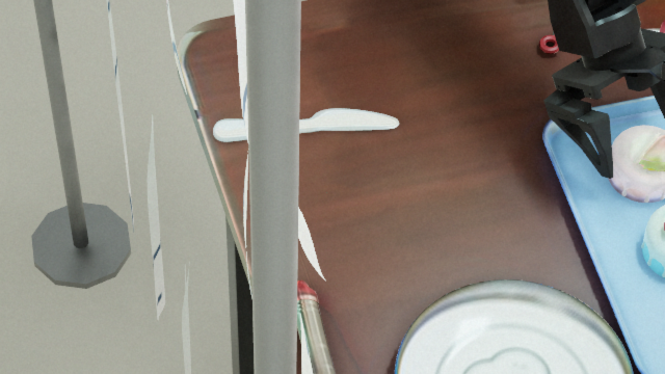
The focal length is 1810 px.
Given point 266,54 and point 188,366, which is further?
point 188,366

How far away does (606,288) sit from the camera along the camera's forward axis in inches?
62.60

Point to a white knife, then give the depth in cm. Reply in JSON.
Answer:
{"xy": [356, 123], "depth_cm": 171.2}

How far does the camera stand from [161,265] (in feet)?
7.34

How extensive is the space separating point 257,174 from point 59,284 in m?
1.73

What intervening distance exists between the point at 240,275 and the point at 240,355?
171mm

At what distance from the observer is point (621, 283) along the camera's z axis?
5.286 feet

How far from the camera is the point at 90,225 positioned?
99.40 inches

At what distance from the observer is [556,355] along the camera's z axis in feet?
5.13

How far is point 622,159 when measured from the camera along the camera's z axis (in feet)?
5.41

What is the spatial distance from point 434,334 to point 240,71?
1.451 ft

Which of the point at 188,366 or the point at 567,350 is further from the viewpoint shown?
the point at 188,366

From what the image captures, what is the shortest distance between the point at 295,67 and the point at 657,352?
0.91 m

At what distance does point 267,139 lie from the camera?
2.503ft

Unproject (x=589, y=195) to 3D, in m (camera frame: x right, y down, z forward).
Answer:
(0.236, 0.008, 1.667)

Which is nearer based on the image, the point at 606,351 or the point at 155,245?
the point at 606,351

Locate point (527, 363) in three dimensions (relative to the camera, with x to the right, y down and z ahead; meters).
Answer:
(0.167, 0.151, 1.557)

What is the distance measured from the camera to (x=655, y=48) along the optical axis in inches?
62.88
